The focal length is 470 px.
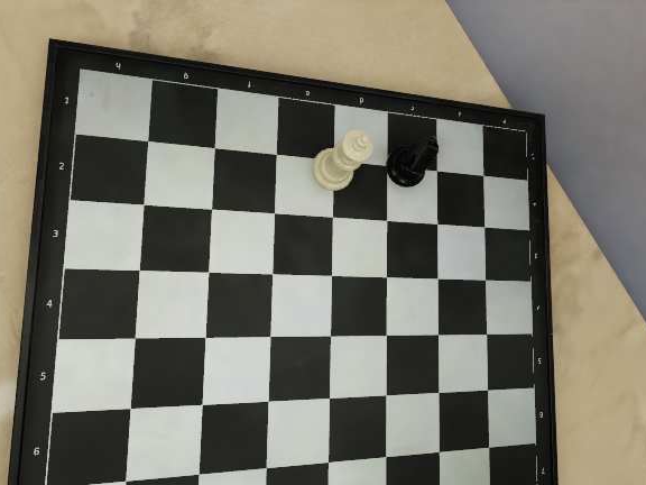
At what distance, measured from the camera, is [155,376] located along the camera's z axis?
0.250 meters

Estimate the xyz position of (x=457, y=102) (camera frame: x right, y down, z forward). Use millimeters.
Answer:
(91, -95, 312)

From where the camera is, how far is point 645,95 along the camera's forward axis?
300 millimetres

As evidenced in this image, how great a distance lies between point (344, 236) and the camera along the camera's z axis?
0.933 ft

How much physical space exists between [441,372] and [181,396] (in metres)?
0.155

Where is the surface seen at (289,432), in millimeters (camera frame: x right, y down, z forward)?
(-18, 107, 264)

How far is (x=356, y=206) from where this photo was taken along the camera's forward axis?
0.288 m

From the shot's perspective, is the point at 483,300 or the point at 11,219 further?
the point at 483,300

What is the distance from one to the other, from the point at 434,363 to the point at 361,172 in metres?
0.129

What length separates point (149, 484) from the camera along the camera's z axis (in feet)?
0.802

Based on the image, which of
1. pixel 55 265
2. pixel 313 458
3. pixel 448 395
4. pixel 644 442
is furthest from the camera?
pixel 644 442

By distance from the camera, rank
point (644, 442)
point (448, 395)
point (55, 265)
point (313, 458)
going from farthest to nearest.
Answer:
point (644, 442)
point (448, 395)
point (313, 458)
point (55, 265)

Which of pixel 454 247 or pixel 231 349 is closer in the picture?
pixel 231 349

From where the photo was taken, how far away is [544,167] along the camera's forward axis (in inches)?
12.77

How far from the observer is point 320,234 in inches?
11.05

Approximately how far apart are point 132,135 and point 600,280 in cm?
34.8

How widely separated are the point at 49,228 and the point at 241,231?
96 mm

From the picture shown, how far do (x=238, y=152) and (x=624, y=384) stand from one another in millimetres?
336

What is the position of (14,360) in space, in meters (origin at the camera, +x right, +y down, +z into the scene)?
(-0.163, 0.063, 0.255)

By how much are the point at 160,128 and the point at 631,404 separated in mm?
391

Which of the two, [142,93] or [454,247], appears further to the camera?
[454,247]

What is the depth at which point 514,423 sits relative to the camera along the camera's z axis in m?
0.299

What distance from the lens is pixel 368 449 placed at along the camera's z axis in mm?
274
